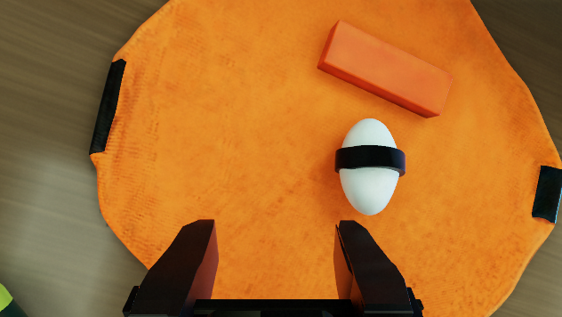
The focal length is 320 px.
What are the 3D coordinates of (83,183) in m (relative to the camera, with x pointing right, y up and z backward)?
(-0.112, -0.014, -0.179)

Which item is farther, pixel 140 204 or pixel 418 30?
pixel 418 30

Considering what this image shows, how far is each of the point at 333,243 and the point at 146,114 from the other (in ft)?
0.458

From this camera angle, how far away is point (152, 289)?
0.333 feet

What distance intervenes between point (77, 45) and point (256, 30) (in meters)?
0.103

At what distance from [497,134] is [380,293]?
196 millimetres

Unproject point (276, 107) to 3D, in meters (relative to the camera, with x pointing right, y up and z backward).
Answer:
(-0.003, 0.032, -0.200)

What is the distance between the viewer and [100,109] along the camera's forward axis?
174 mm

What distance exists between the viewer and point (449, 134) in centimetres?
22.5

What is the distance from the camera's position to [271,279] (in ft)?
0.647

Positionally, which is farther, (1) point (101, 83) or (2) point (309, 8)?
(2) point (309, 8)

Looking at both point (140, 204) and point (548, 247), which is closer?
point (140, 204)

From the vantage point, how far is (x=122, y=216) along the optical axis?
18.0 cm

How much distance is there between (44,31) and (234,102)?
111 mm

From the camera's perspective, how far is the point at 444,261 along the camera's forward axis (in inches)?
8.73

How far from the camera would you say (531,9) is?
0.801 ft

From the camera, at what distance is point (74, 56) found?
18.0 centimetres
